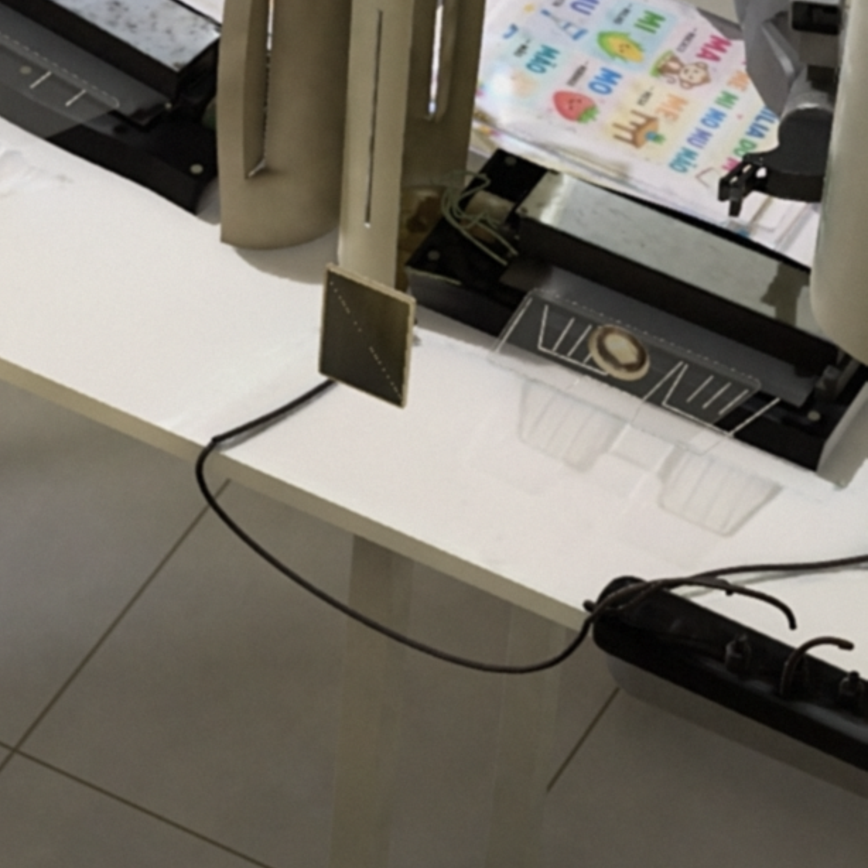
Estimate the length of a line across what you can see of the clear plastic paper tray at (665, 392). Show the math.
Real size ≈ 18.9 cm
Edges: (509, 323), (723, 415)
Size in pixels = √((723 - 509)² + (415 - 323)²) = 233 px
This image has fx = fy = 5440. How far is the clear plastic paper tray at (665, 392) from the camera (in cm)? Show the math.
Depth = focal length · real size / size in pixels = 5440 · 18.9 / 233 = 441.3 cm
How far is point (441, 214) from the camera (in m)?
4.475
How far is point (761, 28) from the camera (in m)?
4.404
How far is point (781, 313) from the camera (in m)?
4.270
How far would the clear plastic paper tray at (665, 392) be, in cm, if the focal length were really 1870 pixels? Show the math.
Depth = focal length · real size / size in pixels = 1870 · 18.9 / 233 = 151.7 cm
